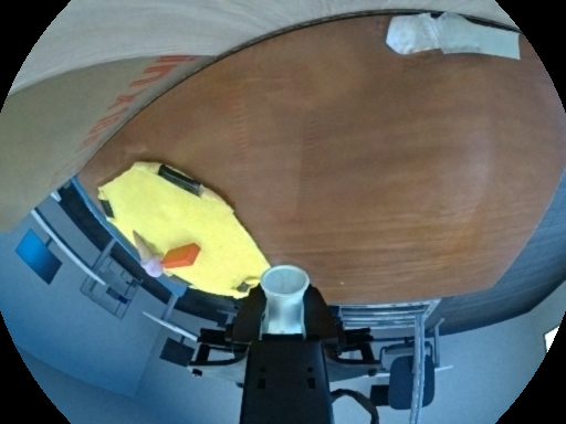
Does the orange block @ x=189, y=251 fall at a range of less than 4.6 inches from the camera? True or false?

false

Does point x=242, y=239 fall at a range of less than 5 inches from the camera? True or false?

false

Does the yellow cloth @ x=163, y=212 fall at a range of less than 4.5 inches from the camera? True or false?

false

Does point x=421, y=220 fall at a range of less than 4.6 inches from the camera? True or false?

false

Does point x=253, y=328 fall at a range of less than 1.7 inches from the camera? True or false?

false

